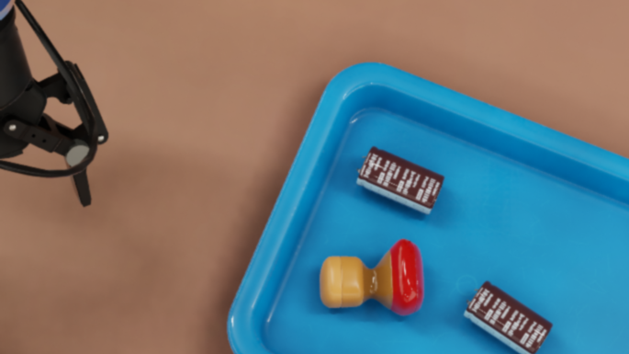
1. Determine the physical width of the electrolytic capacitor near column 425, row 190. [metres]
0.03 metres
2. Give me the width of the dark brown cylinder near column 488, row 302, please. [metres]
0.03 metres
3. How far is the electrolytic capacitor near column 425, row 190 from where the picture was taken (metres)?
1.84 metres
